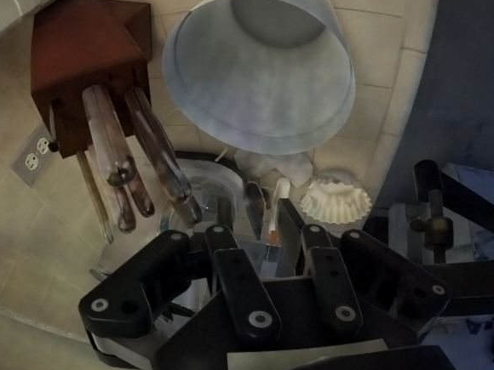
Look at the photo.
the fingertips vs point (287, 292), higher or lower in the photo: Higher.
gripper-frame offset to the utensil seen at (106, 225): Left 4.9 inches, down 2.1 inches and forward 3.0 inches.
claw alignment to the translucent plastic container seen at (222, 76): Left 0.4 inches and up 3.2 inches.
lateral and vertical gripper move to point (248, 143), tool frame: Right 0.4 inches and up 0.8 inches.
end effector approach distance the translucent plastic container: 6.1 inches.
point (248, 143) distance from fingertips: 4.1 inches.
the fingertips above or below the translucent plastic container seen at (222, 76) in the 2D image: Below.
